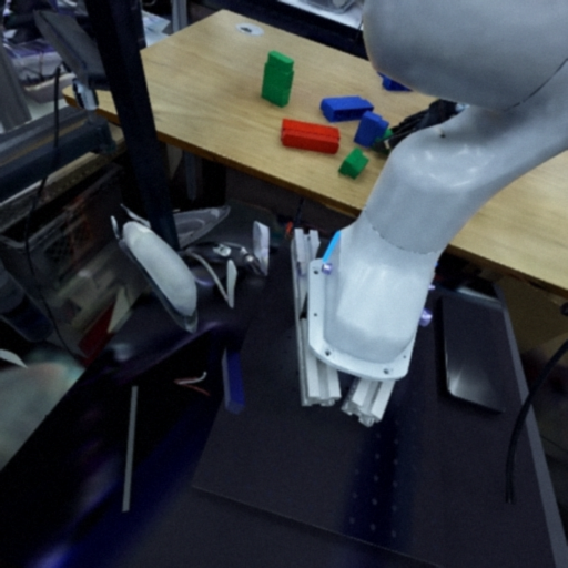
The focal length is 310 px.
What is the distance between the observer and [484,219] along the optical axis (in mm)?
665

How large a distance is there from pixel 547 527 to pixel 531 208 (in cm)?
62.4

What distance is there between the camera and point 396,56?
22.0cm

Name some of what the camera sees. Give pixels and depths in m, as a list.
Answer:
- black slab [470, 350]: 0.535 m
- green toy brick [274, 99]: 0.767 m
- red toy brick [297, 139]: 0.664 m
- blue toy brick [369, 132]: 0.711 m

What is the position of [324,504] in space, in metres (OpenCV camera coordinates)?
(0.048, 0.260, 0.372)

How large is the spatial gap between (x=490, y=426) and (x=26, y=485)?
620 mm

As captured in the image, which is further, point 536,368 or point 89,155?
point 536,368

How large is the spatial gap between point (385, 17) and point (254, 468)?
0.447 meters

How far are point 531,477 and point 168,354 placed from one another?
55.5cm

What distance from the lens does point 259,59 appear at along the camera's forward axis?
90.9cm

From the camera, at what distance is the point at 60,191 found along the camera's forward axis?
878mm

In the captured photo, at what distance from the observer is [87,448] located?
376 mm

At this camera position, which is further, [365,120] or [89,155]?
[89,155]

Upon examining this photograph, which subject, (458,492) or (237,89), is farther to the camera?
(237,89)

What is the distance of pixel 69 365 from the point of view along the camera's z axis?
42.52 inches

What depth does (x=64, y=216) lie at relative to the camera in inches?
34.10

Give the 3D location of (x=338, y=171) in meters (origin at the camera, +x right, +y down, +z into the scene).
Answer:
(0.115, -0.235, 0.657)

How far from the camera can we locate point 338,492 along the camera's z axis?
38.2 centimetres
